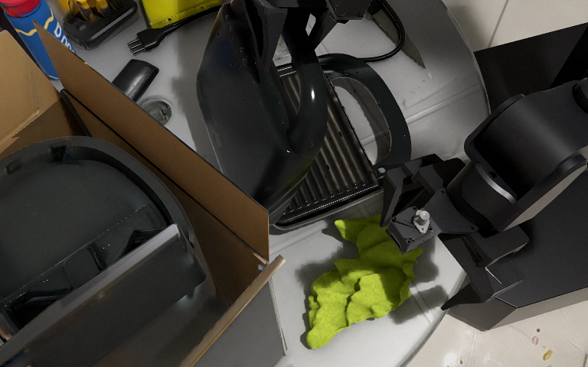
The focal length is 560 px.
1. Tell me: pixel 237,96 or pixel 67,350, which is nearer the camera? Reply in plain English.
Pixel 67,350 sits closer.
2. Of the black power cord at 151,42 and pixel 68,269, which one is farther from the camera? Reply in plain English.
I'd go with the black power cord at 151,42.
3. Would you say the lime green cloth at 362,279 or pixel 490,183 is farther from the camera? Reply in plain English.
The lime green cloth at 362,279 is deeper.
